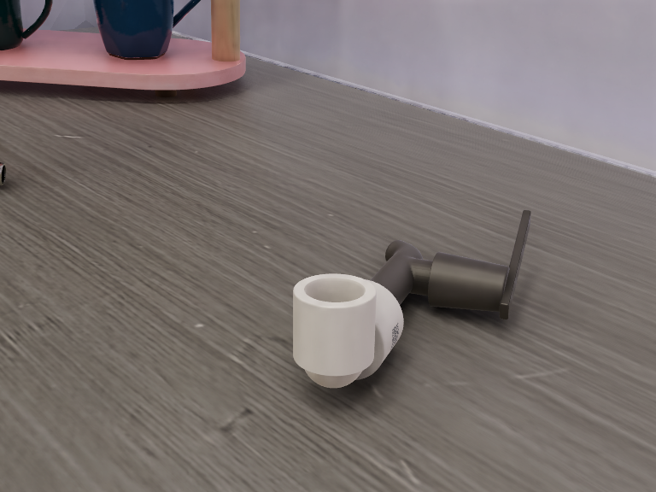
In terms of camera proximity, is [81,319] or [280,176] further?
[280,176]

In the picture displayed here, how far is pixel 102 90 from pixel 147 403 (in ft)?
1.644

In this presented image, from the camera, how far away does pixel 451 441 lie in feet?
0.906

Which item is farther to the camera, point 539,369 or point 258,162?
point 258,162

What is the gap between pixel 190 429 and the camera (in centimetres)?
27.4

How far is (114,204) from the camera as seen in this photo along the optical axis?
459mm

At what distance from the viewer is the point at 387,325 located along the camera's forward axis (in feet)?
0.963

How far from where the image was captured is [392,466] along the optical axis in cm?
26.2

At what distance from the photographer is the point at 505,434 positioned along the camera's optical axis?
0.924ft

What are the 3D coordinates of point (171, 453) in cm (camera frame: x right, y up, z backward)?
(-6.0, -8.0, -26.2)

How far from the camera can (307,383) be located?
0.303 m

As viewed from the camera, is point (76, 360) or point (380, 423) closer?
point (380, 423)

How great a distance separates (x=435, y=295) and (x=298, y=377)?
8.8 cm

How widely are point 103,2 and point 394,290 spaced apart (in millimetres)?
498

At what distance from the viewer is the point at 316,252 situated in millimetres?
415

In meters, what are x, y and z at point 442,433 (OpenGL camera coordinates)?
(0.047, -0.077, -0.280)

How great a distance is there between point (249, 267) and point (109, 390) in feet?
0.403
